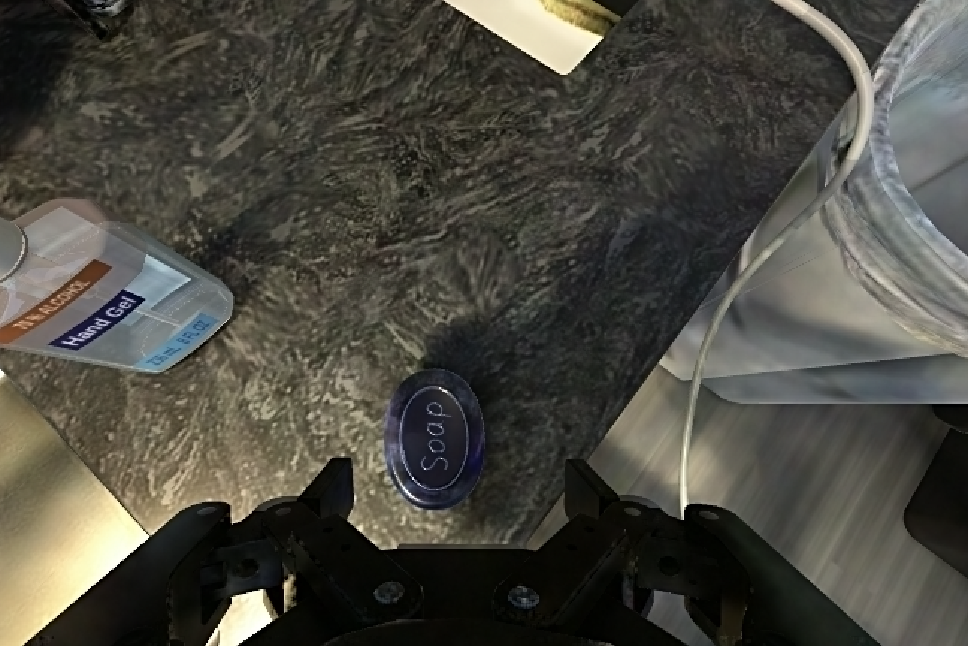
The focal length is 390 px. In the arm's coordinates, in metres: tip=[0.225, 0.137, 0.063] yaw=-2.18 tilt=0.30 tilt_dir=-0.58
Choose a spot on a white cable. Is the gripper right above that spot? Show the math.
White cable: at (856, 68)
Where the gripper would land: (458, 458)
Offset right in the picture ~ 0.290 m
Offset up in the picture ~ 0.269 m
Picture right, in the arm's axes = (cos(yaw), sin(yaw)) = (cos(-2.18), sin(-2.18)) = (-0.572, -0.820)
Picture up, in the arm's axes = (-sin(yaw), cos(yaw)) = (0.820, -0.572)
Move = offset right * picture right + offset up * picture up = 0.290 * (-0.572, -0.820) + 0.269 * (0.820, -0.572) = (0.055, -0.392) m
New position = tip + move = (0.225, 0.137) + (0.055, -0.392) = (0.280, -0.255) m
Length of the move = sqrt(0.055**2 + (-0.392)**2) = 0.396 m
Lined up (within 0.02 m)? 0.396 >= 0.02, so no
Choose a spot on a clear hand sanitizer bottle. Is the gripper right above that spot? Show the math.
Clear hand sanitizer bottle: at (121, 305)
Where the gripper would land: (458, 458)
Offset right in the picture ~ -0.157 m
Offset up in the picture ~ 0.070 m
Picture right, in the arm's axes = (cos(yaw), sin(yaw)) = (cos(-2.18), sin(-2.18)) = (-0.572, -0.820)
Picture up, in the arm's axes = (-sin(yaw), cos(yaw)) = (0.820, -0.572)
Move = offset right * picture right + offset up * picture up = -0.157 * (-0.572, -0.820) + 0.070 * (0.820, -0.572) = (0.147, 0.089) m
New position = tip + move = (0.225, 0.137) + (0.147, 0.089) = (0.372, 0.226) m
Length of the move = sqrt(0.147**2 + 0.089**2) = 0.172 m
Lined up (within 0.02 m)? 0.172 >= 0.02, so no
